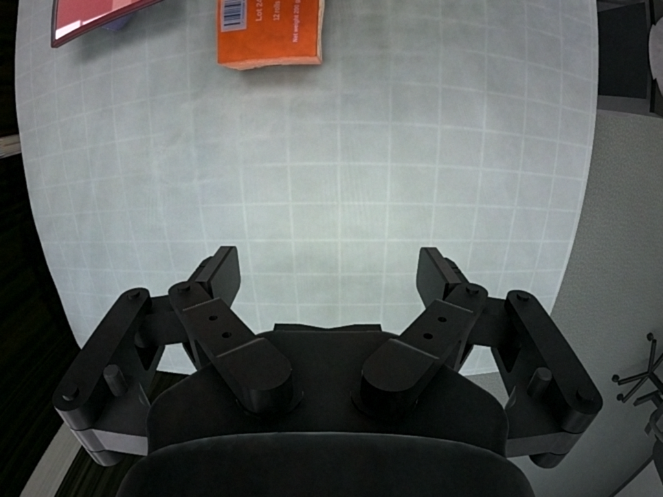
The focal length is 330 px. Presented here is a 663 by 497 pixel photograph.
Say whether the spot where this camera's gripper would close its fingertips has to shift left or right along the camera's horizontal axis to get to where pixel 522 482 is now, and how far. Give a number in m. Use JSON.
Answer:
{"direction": "right", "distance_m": 0.027}

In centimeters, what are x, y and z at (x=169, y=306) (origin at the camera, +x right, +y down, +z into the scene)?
(-5.7, 2.0, 10.4)

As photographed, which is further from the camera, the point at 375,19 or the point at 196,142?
the point at 196,142

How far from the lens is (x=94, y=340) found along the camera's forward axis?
0.249 feet

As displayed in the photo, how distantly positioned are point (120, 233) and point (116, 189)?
2.11 inches

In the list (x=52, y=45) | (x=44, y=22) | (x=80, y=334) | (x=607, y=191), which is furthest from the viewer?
(x=607, y=191)

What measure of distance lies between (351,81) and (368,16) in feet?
0.21

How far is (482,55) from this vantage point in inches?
9.82

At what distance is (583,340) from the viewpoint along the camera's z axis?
1350mm

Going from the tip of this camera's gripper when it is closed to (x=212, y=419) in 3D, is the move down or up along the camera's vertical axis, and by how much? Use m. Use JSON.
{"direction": "down", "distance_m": 0.030}

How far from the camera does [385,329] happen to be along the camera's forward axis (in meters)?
0.37

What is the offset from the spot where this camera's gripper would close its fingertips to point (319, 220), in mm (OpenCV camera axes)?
(-10, -33, 162)

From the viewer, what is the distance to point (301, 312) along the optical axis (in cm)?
36.3

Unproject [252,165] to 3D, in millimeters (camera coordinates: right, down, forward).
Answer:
(-74, -78, 297)

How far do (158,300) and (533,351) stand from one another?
12.5 centimetres

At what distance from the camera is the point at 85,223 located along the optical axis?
1.051 feet

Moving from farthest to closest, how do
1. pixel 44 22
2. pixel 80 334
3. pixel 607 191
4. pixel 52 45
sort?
1. pixel 607 191
2. pixel 80 334
3. pixel 44 22
4. pixel 52 45

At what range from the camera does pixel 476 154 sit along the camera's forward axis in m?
0.29

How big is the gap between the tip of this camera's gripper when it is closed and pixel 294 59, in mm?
173

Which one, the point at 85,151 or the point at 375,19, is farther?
the point at 85,151

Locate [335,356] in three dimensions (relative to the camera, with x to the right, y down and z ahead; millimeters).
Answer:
(1, 27, 79)

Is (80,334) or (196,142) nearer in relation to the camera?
(196,142)

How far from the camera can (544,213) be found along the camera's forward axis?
12.27 inches

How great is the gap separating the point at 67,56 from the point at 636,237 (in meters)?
2.00

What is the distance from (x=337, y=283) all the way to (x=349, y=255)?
0.04m

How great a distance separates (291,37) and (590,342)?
198.3 cm

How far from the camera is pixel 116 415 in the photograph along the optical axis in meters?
0.06
